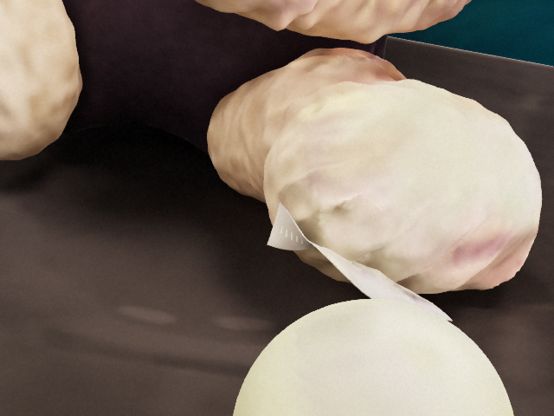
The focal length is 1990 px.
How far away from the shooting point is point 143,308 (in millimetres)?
557

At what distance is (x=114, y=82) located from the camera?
60.9 cm

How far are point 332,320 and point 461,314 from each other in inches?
5.45

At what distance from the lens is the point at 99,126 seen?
0.67m

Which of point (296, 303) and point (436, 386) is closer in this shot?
point (436, 386)

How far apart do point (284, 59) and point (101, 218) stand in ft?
0.24

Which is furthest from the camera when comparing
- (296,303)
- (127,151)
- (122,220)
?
(127,151)

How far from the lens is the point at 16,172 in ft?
2.07

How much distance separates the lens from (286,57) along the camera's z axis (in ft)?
1.95

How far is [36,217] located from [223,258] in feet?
0.20

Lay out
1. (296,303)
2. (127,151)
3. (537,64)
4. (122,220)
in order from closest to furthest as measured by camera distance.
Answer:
(296,303) → (122,220) → (127,151) → (537,64)

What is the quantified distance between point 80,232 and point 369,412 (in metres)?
0.20

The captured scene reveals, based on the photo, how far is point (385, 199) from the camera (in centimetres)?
52.2

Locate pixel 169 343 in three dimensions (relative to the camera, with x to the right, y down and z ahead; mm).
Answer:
(-29, 37, 541)

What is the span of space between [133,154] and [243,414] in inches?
8.94

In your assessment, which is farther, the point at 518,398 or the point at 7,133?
the point at 7,133

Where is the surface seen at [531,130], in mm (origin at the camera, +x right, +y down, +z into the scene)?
(87, -27, 682)

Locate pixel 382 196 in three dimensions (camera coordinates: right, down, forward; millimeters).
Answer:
(28, -3, 522)

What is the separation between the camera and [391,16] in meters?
0.55

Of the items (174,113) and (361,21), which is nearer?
(361,21)

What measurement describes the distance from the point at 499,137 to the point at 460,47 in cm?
24.8

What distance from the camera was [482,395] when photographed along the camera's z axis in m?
0.42

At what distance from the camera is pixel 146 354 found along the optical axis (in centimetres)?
53.5
